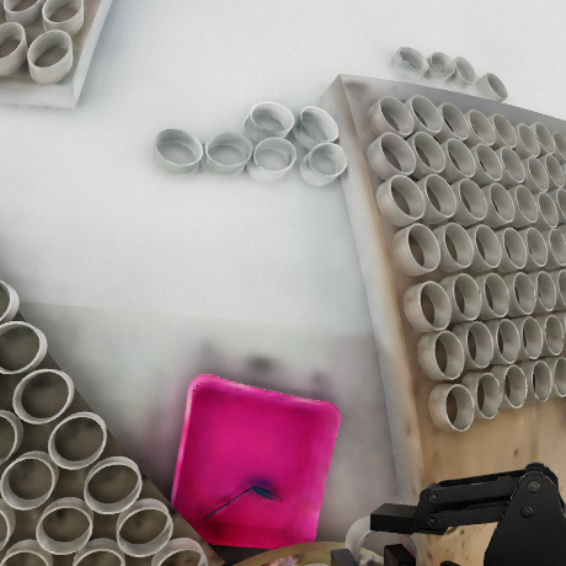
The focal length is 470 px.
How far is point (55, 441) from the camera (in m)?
0.247
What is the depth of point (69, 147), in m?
0.288
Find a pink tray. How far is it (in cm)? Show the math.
Pixel: (213, 450)
Endpoints: (233, 546), (267, 390)
Size in the image = √((267 − 233)² + (546 − 390)²) = 160 px
Real size ≈ 10.3 cm
Depth = focal length × real size / size in the image = 470 × 10.3 / 160 = 30.3 cm
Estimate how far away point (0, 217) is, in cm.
27.3
